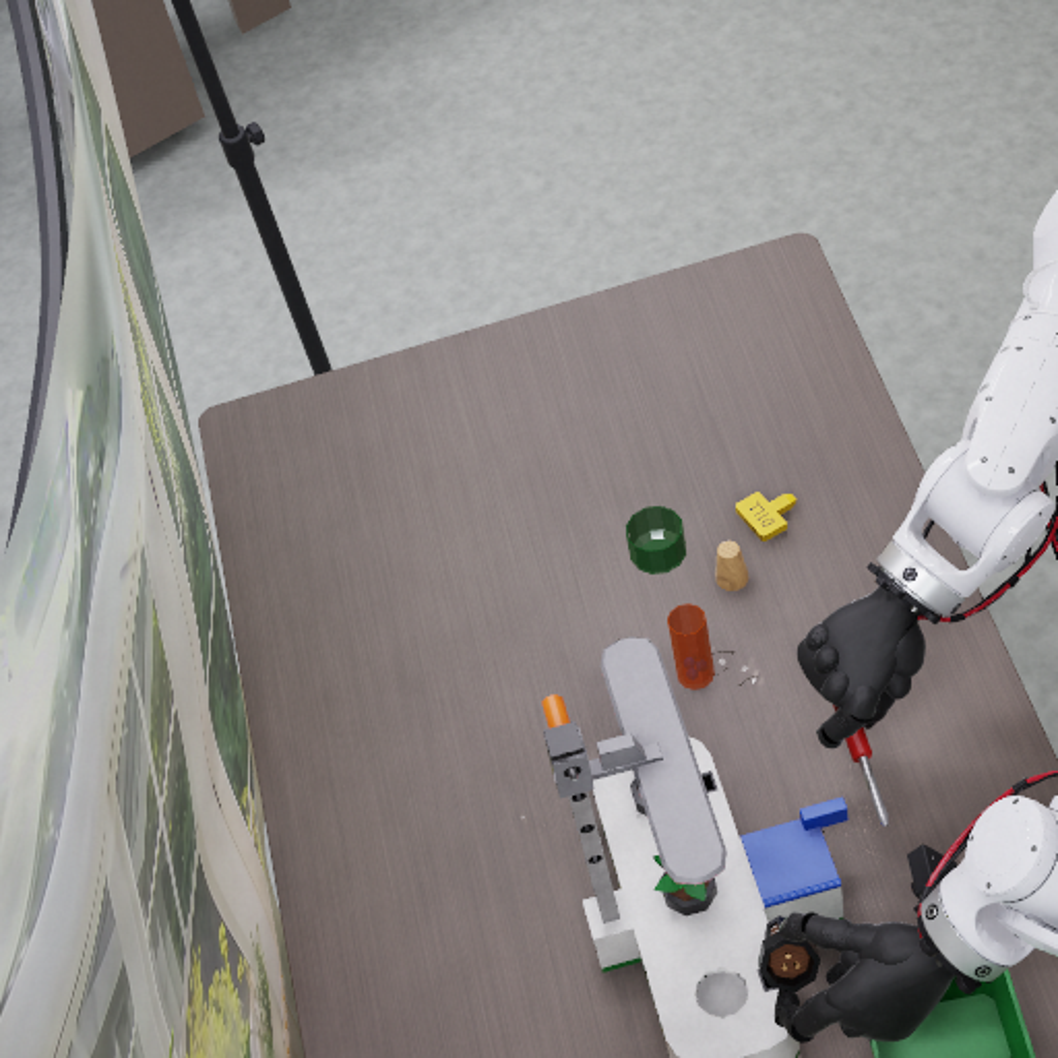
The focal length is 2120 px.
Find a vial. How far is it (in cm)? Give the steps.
Pixel: (687, 627)
Opposite edges: (671, 650), (710, 643)
Size in pixels = √((710 − 671)² + (650 − 643)²) = 40 px
True size ≈ 3.8 cm
Distance = focal length × true size ÷ size in pixels = 2120 × 3.8 ÷ 40 = 201.4 cm
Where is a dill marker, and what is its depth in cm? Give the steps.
Pixel: (763, 513)
Opposite edges: (748, 525), (793, 495)
Size in pixels = √((793 − 748)² + (525 − 495)²) = 54 px
True size ≈ 5.8 cm
Distance = focal length × true size ÷ size in pixels = 2120 × 5.8 ÷ 54 = 227.7 cm
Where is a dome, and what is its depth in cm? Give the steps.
Pixel: (645, 538)
Opposite edges: (656, 506), (656, 573)
Size in pixels = 573 − 506 = 67 px
True size ≈ 6.9 cm
Distance = focal length × true size ÷ size in pixels = 2120 × 6.9 ÷ 67 = 218.3 cm
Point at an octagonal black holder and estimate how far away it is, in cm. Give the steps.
Pixel: (815, 957)
Opposite edges: (764, 940), (811, 983)
Size in pixels = √((811 − 764)² + (983 − 940)²) = 64 px
True size ≈ 5.1 cm
Distance = focal length × true size ÷ size in pixels = 2120 × 5.1 ÷ 64 = 168.9 cm
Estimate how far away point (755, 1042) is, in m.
1.745
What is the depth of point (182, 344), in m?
3.507
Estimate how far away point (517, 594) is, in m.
2.149
